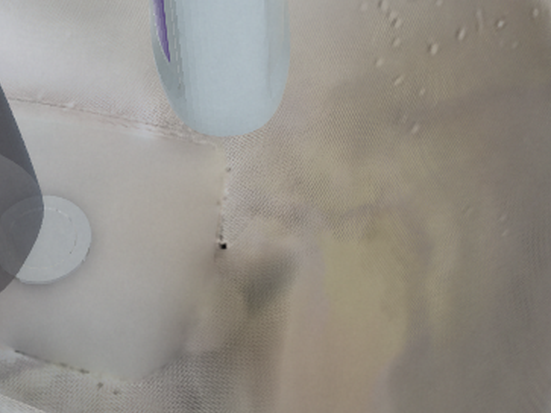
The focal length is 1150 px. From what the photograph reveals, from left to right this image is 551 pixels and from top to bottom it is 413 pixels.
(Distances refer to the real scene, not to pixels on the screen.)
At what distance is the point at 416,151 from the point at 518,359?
140 mm

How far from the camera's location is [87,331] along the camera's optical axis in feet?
1.802

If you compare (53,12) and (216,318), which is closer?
(216,318)

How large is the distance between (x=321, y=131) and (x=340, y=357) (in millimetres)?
114

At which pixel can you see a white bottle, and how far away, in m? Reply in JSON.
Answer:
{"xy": [214, 12], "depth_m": 0.295}

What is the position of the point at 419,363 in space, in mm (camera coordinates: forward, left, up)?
(443, -55, -60)

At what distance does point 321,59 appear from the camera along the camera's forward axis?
560mm

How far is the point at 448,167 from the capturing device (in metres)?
0.471

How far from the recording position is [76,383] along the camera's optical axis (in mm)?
535

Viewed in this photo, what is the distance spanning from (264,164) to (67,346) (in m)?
0.137

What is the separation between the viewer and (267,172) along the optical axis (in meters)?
0.590

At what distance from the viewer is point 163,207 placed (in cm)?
58.7

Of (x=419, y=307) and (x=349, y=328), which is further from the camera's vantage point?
(x=349, y=328)

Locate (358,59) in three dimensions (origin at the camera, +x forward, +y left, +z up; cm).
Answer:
(53.5, -3.8, 6.8)

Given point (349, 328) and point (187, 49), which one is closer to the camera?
point (187, 49)

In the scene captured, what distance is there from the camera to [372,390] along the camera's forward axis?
0.479m

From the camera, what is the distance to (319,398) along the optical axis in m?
0.519

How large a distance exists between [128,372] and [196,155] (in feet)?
0.412
